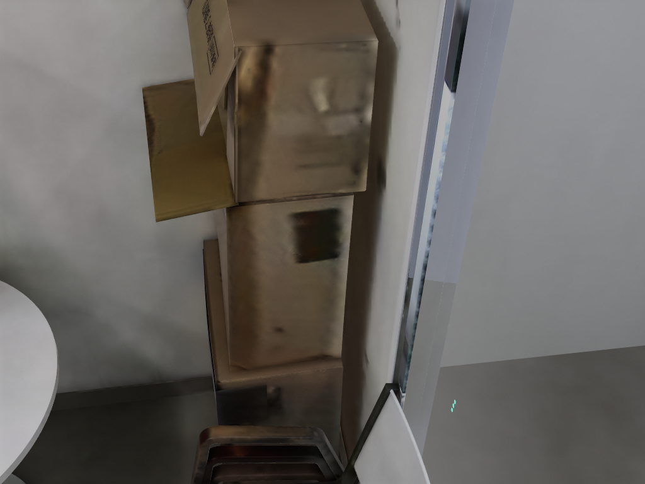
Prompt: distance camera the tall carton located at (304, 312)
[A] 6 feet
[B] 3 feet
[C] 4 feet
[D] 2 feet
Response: [A]

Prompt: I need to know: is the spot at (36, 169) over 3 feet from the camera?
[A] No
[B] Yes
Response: [B]

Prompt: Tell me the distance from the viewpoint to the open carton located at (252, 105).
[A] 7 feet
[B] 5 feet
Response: [B]

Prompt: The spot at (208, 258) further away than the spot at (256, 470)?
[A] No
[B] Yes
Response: [B]

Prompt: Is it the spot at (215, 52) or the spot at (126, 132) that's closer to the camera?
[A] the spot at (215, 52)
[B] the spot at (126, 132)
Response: [A]

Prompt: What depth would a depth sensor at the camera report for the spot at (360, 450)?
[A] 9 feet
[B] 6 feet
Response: [B]

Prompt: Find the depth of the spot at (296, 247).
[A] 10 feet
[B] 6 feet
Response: [B]

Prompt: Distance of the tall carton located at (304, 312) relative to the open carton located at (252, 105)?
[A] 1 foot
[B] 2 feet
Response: [B]

